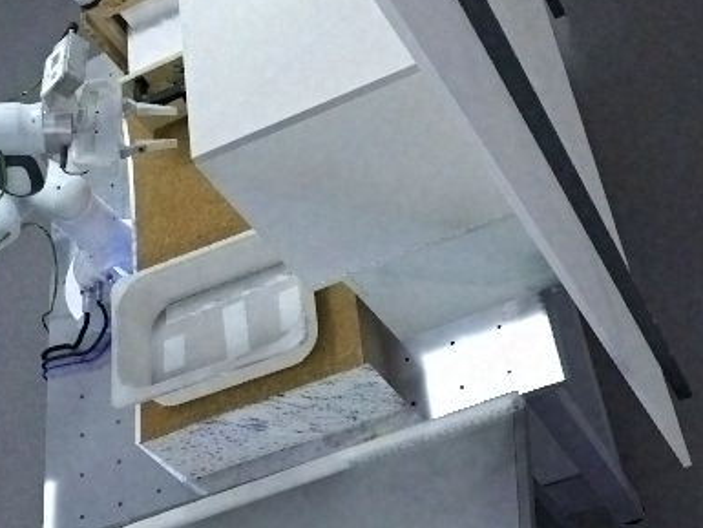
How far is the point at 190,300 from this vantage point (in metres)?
2.445

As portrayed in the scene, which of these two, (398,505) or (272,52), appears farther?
(398,505)

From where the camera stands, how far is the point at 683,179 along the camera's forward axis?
3293 mm

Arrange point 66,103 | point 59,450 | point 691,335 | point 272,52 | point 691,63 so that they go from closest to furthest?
point 272,52 < point 66,103 < point 59,450 < point 691,335 < point 691,63

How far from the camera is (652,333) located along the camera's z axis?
2721 mm

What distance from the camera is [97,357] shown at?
2726 millimetres

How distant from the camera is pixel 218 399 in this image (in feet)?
7.514

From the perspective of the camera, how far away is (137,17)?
2.774 meters

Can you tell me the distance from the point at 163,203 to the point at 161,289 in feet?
0.891

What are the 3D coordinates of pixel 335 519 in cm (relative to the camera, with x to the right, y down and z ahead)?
(-3.1, 47.5, 227.8)

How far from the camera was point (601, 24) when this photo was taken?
3688mm

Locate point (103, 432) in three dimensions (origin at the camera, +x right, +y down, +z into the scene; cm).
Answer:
(-53.9, 36.5, 262.9)

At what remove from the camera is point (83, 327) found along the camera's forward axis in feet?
9.016

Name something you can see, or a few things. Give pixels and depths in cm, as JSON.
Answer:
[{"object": "white plastic tub", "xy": [220, 344], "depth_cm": 235.4}]

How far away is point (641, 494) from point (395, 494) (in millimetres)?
892

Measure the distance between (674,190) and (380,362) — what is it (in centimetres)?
127.8

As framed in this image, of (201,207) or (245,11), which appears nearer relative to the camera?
(245,11)

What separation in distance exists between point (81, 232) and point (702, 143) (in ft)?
5.550
